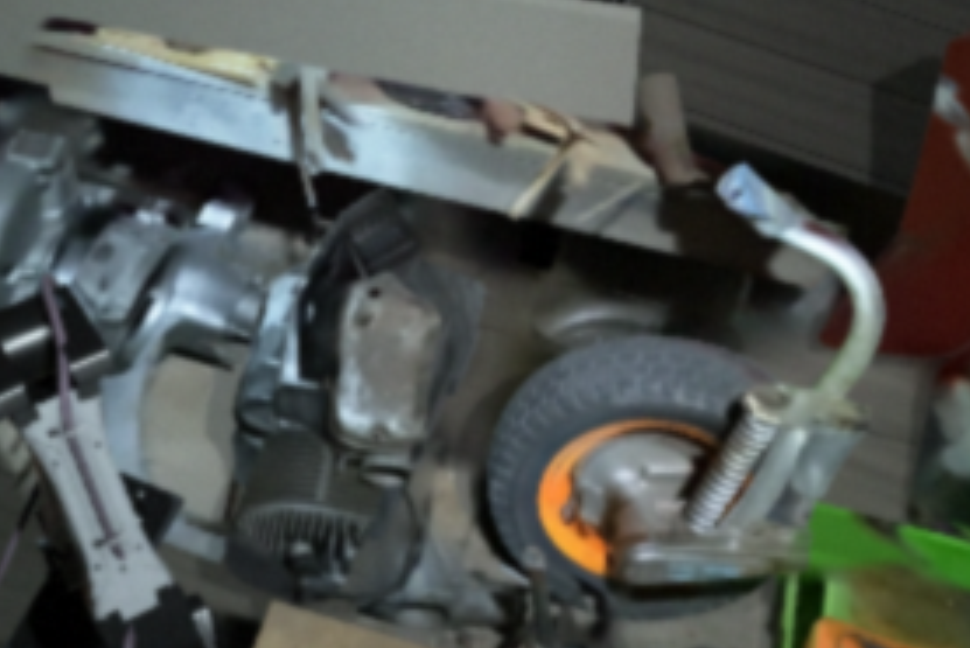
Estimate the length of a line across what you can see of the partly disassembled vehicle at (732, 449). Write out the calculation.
True span ~ 30.2 cm
Endpoints: (617, 336), (808, 525)
Apparent span = sqrt((808 - 617)**2 + (525 - 336)**2) = 269 px
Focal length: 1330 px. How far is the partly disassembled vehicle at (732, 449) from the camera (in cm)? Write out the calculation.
Distance from the camera = focal length * true span / apparent span = 1330 * 30.2 / 269 = 149.3 cm
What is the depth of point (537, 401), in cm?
144.4
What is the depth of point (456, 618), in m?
1.534
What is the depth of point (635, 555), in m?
1.401
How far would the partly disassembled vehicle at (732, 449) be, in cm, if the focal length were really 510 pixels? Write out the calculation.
Distance from the camera = focal length * true span / apparent span = 510 * 30.2 / 269 = 57.3 cm
